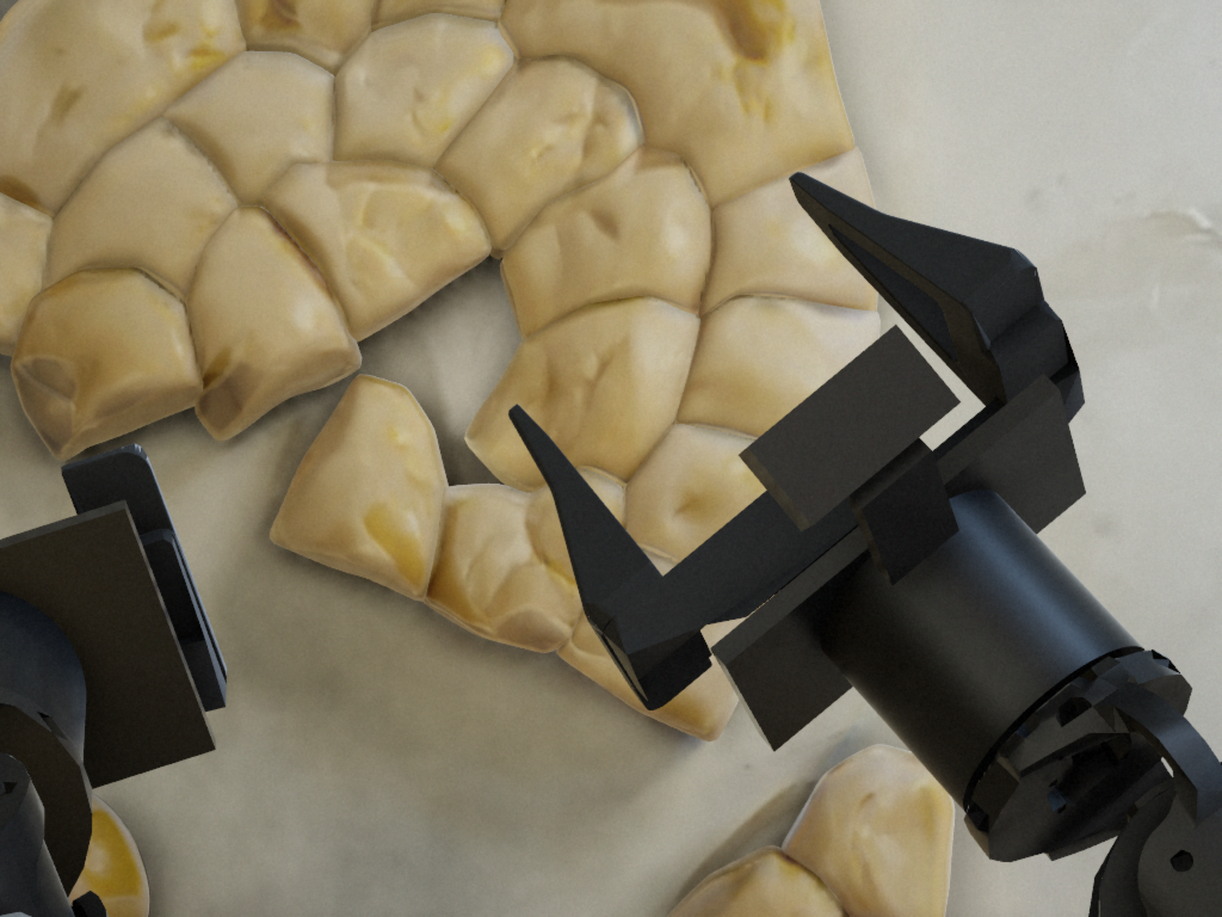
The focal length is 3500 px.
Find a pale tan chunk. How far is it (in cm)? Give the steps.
Location: (258, 130)
Endpoints: (212, 163), (328, 73)
Size in the image = sqrt((328 - 212)^2 + (163 - 73)^2) = 147 px
True size ≈ 4.0 cm
Depth = focal length * true size / size in the image = 3500 * 4.0 / 147 = 95.2 cm
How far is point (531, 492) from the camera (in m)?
0.951
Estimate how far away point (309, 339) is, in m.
0.945
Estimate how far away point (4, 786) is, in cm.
70.1
